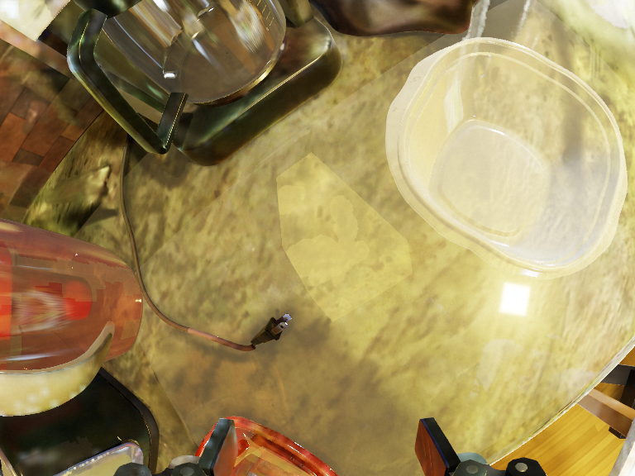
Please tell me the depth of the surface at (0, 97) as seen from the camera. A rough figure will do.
25 cm
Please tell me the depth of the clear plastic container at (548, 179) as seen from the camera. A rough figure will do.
24 cm
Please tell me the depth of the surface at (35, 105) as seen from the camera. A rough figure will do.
31 cm
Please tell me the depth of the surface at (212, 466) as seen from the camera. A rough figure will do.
9 cm
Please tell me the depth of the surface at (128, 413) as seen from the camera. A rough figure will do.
27 cm
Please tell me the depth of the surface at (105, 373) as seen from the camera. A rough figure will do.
32 cm
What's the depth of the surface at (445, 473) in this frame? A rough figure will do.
9 cm
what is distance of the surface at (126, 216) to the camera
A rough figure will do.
35 cm
